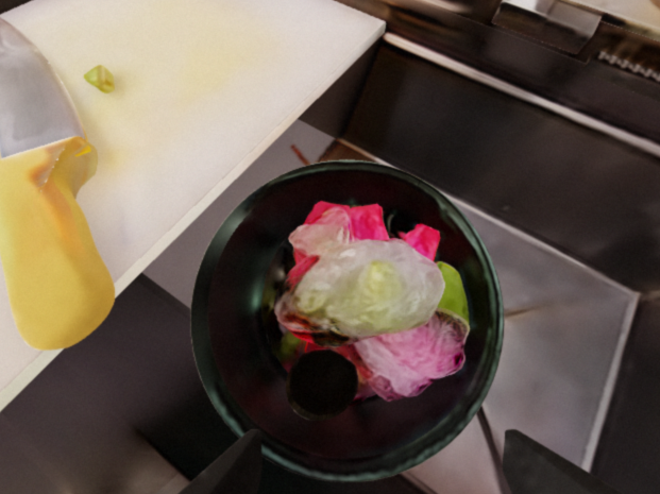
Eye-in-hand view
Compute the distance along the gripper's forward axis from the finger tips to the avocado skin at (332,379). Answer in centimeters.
Around 15.4 cm.
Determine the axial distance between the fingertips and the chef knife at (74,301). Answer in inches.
Around 1.4 in.
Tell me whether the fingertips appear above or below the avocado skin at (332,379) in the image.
Below.
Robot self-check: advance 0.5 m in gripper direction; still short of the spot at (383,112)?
Nope.
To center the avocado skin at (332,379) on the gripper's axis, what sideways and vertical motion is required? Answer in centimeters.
Left by 2.7 cm, down by 9.2 cm.
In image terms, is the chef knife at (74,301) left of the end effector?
Yep.
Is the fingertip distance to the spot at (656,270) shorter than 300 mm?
Nope.
